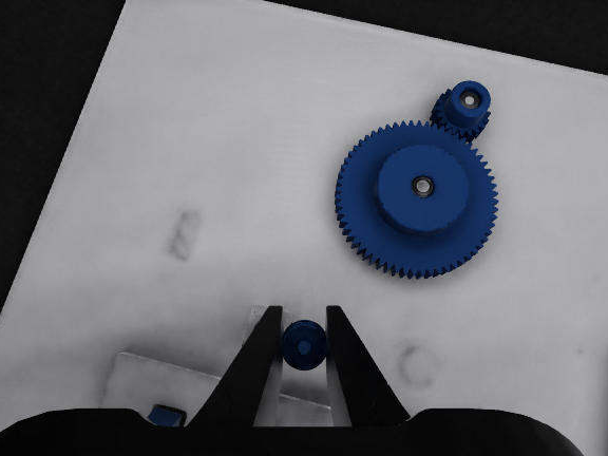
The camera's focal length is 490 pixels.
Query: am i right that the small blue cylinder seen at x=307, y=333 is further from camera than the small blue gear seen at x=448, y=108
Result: No.
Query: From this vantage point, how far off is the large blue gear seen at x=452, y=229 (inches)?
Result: The camera sees the large blue gear seen at x=452, y=229 at a depth of 7.2 inches.
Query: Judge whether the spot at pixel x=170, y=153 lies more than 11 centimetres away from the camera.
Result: Yes.
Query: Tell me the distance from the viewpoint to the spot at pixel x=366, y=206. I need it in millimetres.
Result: From the lens, the spot at pixel x=366, y=206 is about 186 millimetres away.
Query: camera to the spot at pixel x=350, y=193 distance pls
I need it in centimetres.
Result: The estimated depth of the spot at pixel x=350, y=193 from the camera is 18.8 centimetres.
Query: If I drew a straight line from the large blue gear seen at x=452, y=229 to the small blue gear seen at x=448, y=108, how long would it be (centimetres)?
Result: The real-world distance between the large blue gear seen at x=452, y=229 and the small blue gear seen at x=448, y=108 is approximately 4.8 centimetres.
